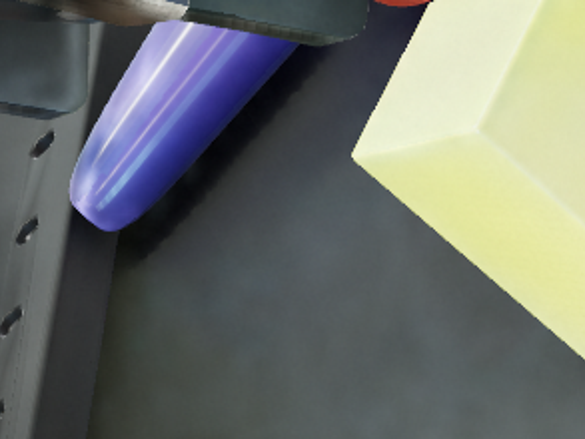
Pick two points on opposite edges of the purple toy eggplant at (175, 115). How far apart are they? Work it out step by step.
Actual size ≈ 2.1 cm
Opposite edges: (125, 71), (209, 145)
Apparent size = √((209 − 125)² + (145 − 71)²) = 112 px
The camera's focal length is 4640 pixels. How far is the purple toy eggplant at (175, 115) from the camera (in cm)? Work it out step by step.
Depth = focal length × actual size / apparent size = 4640 × 2.1 / 112 = 87.0 cm
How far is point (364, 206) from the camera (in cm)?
80.0
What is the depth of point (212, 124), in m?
0.848
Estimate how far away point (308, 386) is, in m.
0.776
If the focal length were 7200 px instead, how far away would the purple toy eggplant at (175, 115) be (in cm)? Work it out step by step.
Depth = focal length × actual size / apparent size = 7200 × 2.1 / 112 = 135.0 cm
